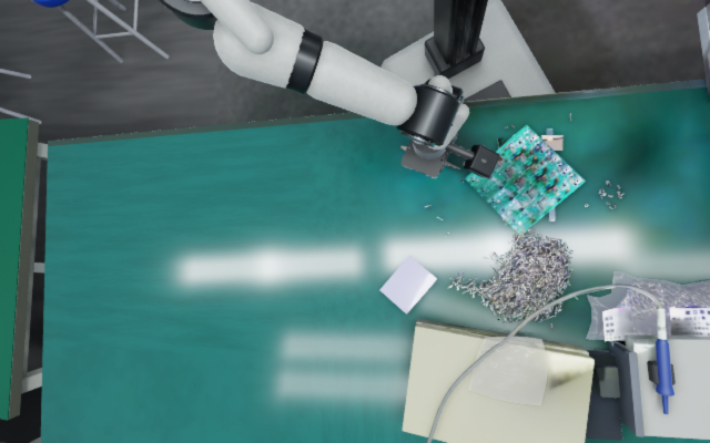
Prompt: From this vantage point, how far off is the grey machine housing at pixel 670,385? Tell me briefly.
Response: Depth: 531 mm.

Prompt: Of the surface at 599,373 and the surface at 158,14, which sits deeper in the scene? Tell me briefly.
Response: The surface at 158,14.

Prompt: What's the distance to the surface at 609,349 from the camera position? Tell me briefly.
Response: Somewhere near 621 mm.

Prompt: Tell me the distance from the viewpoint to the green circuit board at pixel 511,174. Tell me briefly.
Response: Roughly 664 mm.

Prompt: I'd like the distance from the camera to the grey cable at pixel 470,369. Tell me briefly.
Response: The grey cable at pixel 470,369 sits about 585 mm away.

